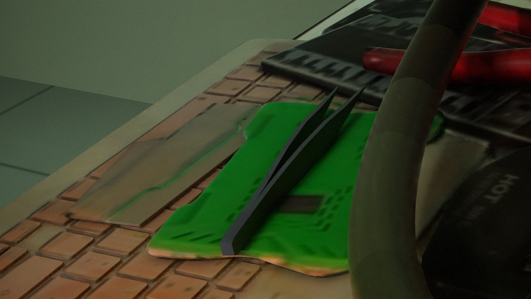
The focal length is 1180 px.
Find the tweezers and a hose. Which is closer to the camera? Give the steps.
Tweezers: pixel (274, 187), depth ≈ 38.1 cm
Hose: pixel (376, 267), depth ≈ 27.2 cm
Comparison: 27.2 < 38.1
Answer: hose
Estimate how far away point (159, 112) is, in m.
0.484
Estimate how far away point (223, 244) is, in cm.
35.4
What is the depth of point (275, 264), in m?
0.360
